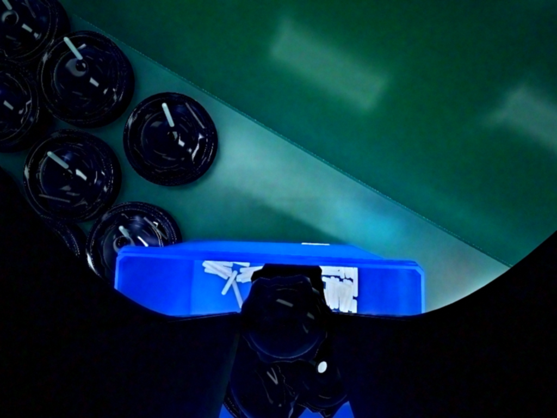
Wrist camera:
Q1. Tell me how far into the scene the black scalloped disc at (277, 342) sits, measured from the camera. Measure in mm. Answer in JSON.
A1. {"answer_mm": 95}

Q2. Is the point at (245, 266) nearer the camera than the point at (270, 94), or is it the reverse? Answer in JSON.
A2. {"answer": "point at (245, 266)"}

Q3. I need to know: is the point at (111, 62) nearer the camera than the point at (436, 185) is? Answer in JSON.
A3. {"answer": true}

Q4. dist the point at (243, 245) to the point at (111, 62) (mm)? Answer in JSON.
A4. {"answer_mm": 152}

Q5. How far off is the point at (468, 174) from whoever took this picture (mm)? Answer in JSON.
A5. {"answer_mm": 168}

